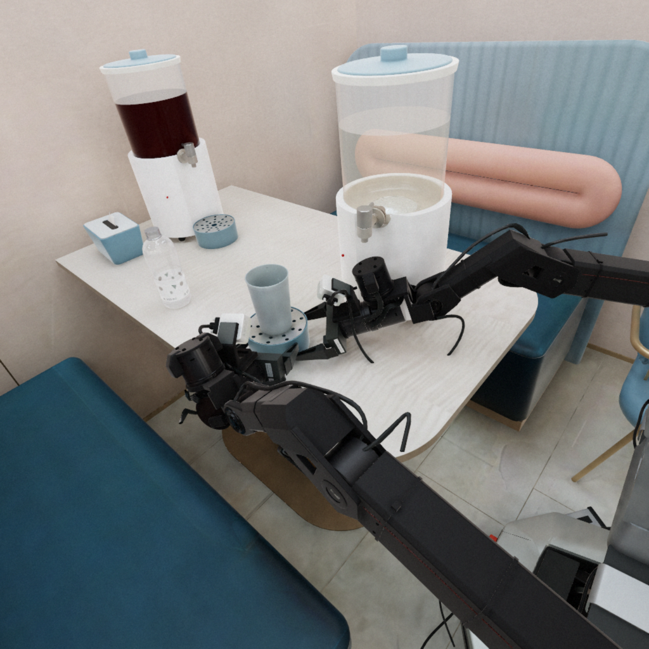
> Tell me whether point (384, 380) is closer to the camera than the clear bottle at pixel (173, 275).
yes
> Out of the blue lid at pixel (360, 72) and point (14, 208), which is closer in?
the blue lid at pixel (360, 72)
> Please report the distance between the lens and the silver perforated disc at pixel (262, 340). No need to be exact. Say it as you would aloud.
seventy-six centimetres
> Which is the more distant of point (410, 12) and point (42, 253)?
point (410, 12)
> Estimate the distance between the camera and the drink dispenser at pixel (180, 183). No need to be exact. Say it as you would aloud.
one hundred thirteen centimetres
